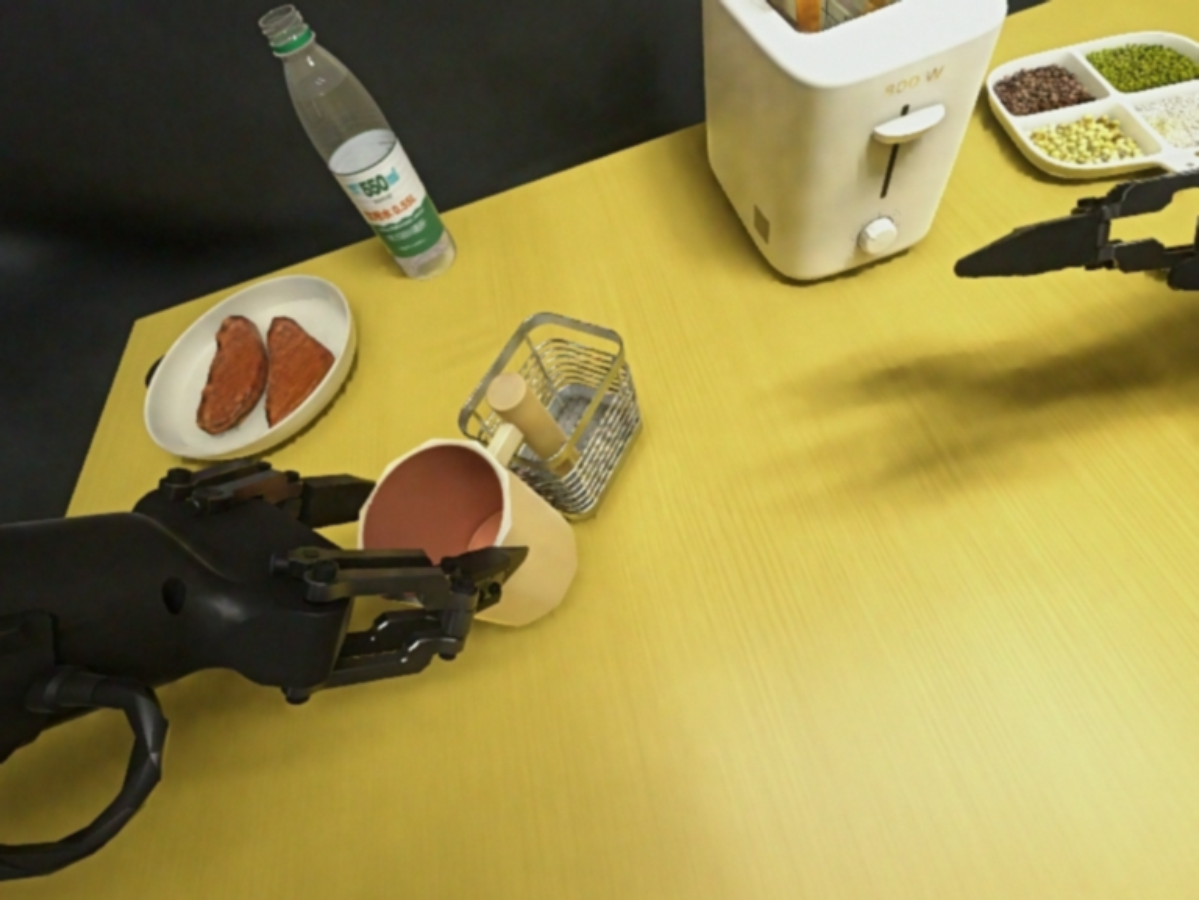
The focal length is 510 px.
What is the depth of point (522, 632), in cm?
34.3
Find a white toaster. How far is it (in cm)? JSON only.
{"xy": [806, 130], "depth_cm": 32.1}
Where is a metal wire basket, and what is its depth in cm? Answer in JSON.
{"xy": [589, 491], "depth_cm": 33.5}
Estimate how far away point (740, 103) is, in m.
0.384
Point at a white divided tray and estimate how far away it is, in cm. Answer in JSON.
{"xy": [1106, 92], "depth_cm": 43.6}
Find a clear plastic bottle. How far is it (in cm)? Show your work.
Position in the image: (364, 144)
Endpoints: (326, 163), (387, 122)
Span in the image = √((387 − 326)² + (163 − 122)²) = 73 px
Real span ≈ 6.2 cm
Depth = focal length × real span / span in the image = 510 × 6.2 / 73 = 43.3 cm
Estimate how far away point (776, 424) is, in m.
0.375
